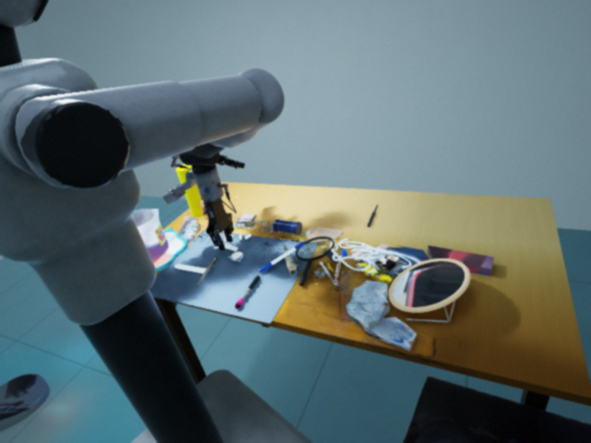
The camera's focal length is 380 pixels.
(1) For this image, determine the depth of the grey angular chunk at pixel 360,305.
a: 144 centimetres
b: 76 centimetres
Solution: b
(2) Which one is closer to the lens, the round table mirror at pixel 415,297 or the dark blue flat slab at pixel 405,253, in this image?
a: the round table mirror
b: the dark blue flat slab
Solution: a
(3) What's the camera depth reading for the surface at 386,318?
a: 25 centimetres
b: 124 centimetres
c: 73 centimetres
d: 43 centimetres
Solution: c
(4) Can you measure the dark blue flat slab at pixel 405,253 to the grey angular chunk at pixel 360,305?
a: 13 centimetres
b: 21 centimetres
Solution: b
(5) Camera distance of the surface at 49,94?
a: 39 centimetres
b: 25 centimetres
c: 61 centimetres
Solution: a
(6) What distance is the surface at 189,161 from the camera at?
a: 48 centimetres
b: 87 centimetres
c: 26 centimetres
d: 160 centimetres
Solution: b
(7) Tell me which of the surface at 171,138 and the surface at 364,198 is more distant from the lens.
a: the surface at 364,198
b: the surface at 171,138
Solution: a
